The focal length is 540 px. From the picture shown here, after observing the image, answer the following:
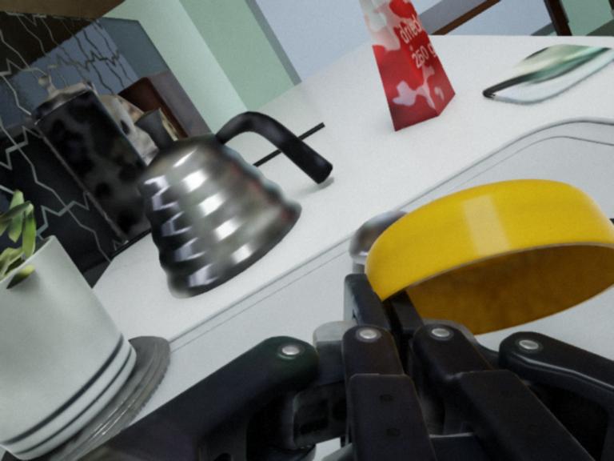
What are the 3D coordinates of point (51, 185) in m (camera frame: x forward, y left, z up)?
(0.793, 0.376, 0.066)

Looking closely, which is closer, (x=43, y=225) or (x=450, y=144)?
(x=450, y=144)

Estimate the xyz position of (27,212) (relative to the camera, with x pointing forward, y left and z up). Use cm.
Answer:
(38.3, 19.9, 1.3)

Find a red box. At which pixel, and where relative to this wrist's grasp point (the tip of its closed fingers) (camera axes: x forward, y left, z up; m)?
(404, 57), offset (0.357, -0.075, 0.191)

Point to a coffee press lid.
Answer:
(41, 110)

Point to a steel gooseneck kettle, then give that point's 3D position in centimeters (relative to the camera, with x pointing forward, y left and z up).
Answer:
[221, 232], at (47.6, 7.6, -0.2)

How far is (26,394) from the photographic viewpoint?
0.33 meters

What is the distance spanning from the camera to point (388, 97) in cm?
56.5

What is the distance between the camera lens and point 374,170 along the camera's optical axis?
0.52 m

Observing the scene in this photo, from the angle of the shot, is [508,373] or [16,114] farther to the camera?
[16,114]

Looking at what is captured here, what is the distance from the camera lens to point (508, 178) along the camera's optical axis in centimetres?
34.7

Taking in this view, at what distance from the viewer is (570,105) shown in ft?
1.31

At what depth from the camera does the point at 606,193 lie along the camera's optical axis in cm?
27.4

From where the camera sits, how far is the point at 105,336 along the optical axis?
1.214 ft

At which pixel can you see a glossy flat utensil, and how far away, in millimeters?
[534, 74], 484 millimeters

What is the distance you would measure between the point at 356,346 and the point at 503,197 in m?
0.06

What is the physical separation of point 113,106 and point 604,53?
764 mm

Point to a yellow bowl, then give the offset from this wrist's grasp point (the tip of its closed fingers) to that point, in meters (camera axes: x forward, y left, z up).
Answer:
(524, 246), offset (-0.042, -0.032, 0.019)

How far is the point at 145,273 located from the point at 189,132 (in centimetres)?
72.4

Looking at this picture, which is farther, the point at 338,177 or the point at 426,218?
the point at 338,177

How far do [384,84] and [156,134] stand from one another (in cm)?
23.5

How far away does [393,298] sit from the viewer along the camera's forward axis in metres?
0.15
